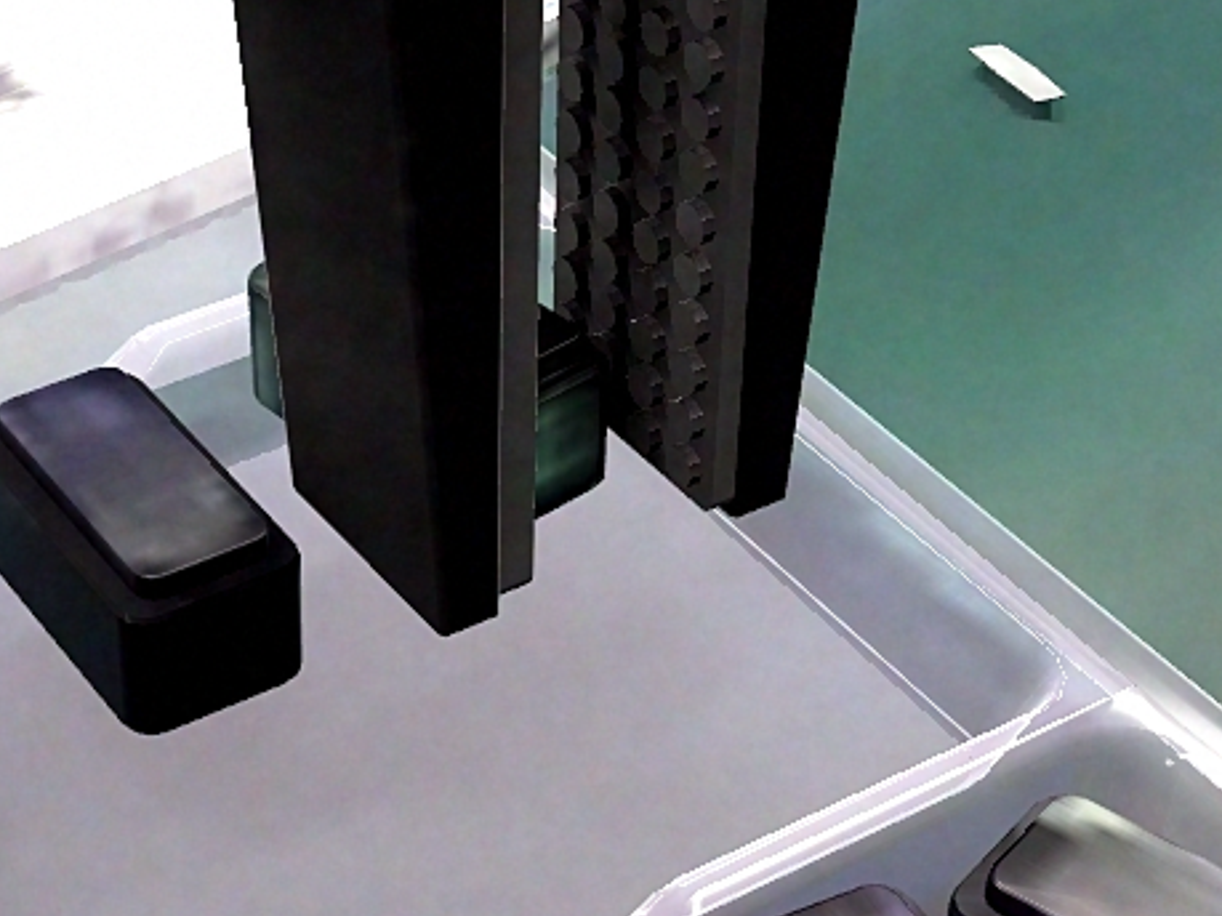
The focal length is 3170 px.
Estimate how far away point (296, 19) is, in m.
0.196
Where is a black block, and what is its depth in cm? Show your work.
Position in the image: (174, 552)
Opposite edges: (14, 397), (259, 694)
Size in pixels = √((259 - 14)² + (694 - 397)²) = 385 px
True size ≈ 2.9 cm
Depth = focal length × true size / size in pixels = 3170 × 2.9 / 385 = 23.9 cm
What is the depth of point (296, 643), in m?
0.227
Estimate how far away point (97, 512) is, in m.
0.223
